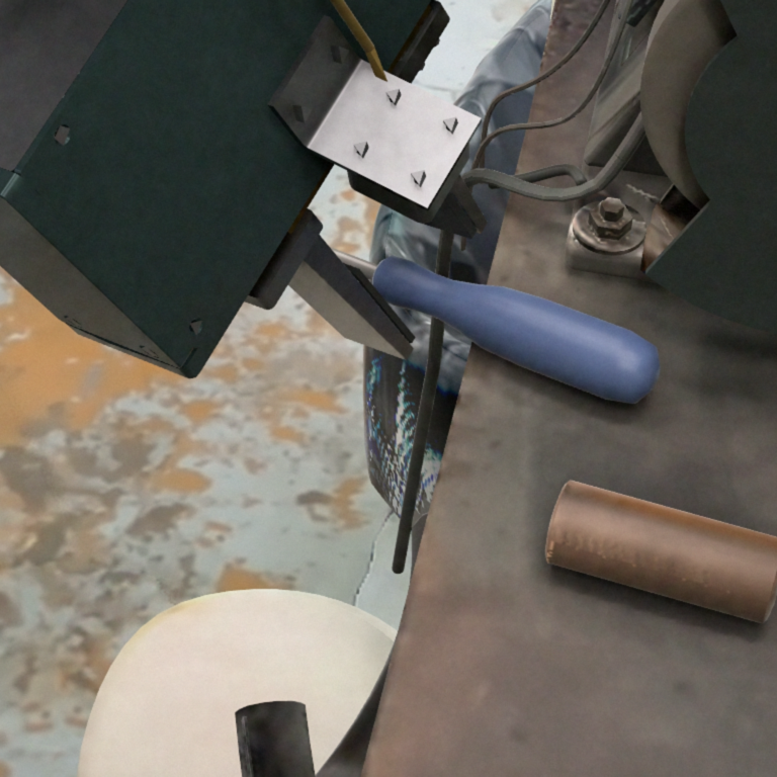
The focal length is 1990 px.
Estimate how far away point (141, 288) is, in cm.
45.8
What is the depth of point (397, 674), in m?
0.50
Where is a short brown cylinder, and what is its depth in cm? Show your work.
Position in the image: (752, 569)
Edges: (653, 592), (676, 510)
Size in the image = √((676 - 653)² + (592 - 510)²) = 85 px
True size ≈ 2.2 cm
Distance = focal length · true size / size in the image = 1990 · 2.2 / 85 = 51.5 cm
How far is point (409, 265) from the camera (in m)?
0.58
